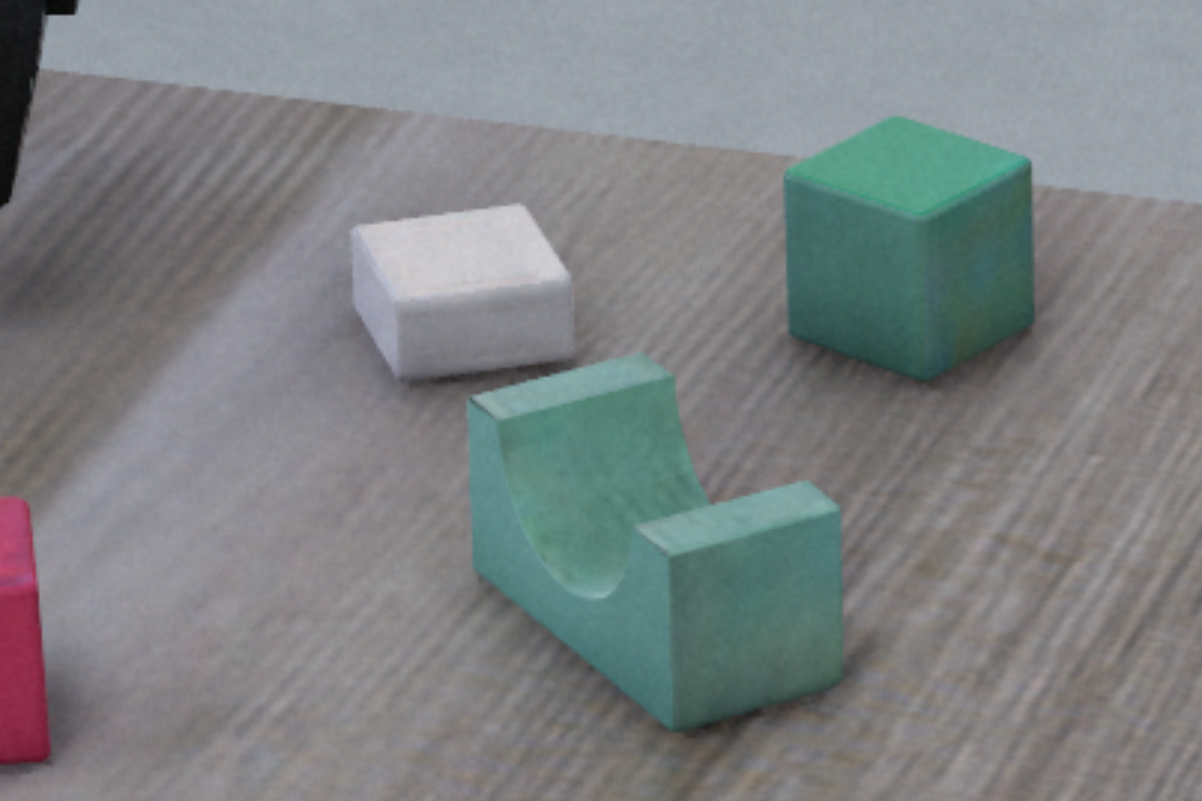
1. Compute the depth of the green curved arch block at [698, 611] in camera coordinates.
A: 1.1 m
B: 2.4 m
A
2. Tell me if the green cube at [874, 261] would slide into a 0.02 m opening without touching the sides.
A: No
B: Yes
A
